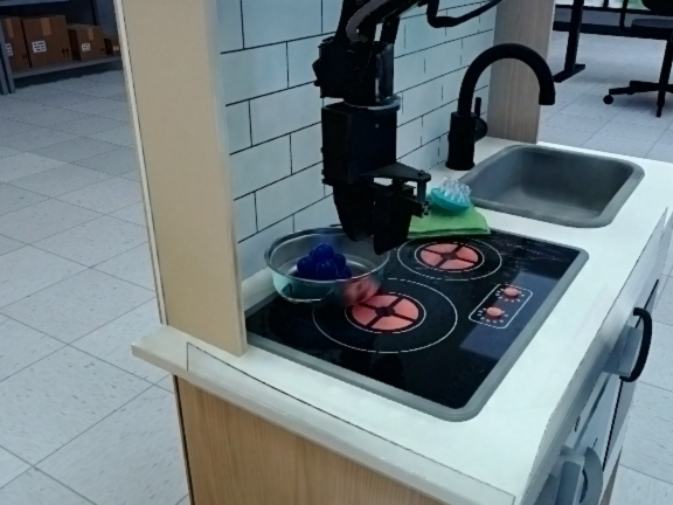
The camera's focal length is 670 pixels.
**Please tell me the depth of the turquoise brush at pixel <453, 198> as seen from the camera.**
65.0 cm

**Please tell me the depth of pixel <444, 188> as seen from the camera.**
65.6 cm

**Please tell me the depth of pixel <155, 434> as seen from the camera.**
139.9 cm

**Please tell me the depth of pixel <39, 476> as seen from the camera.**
130.0 cm

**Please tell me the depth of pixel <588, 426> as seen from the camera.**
55.1 cm

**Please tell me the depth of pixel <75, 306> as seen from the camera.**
187.4 cm

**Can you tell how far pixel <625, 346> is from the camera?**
56.1 cm

